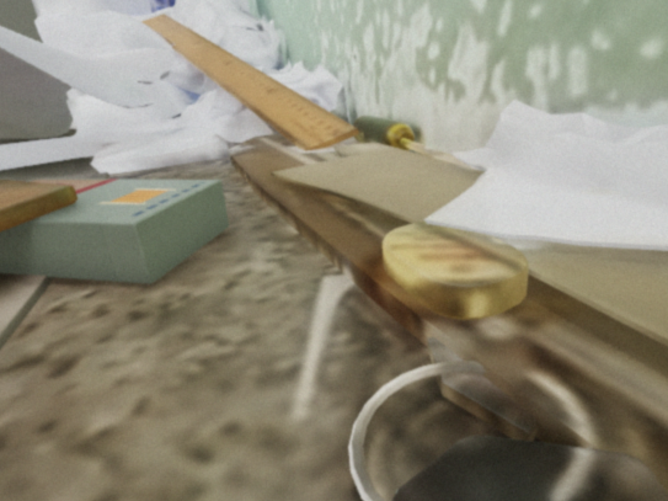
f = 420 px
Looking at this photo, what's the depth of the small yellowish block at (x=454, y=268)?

~8.4 cm

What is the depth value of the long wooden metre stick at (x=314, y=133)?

~27.3 cm

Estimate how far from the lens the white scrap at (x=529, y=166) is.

~13.5 cm

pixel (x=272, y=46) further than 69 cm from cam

no

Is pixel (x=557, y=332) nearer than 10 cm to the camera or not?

yes

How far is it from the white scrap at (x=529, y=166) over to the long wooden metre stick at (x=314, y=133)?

~16.4 cm

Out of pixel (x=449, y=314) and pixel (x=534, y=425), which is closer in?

pixel (x=534, y=425)

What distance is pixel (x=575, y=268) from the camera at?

~8.2 cm

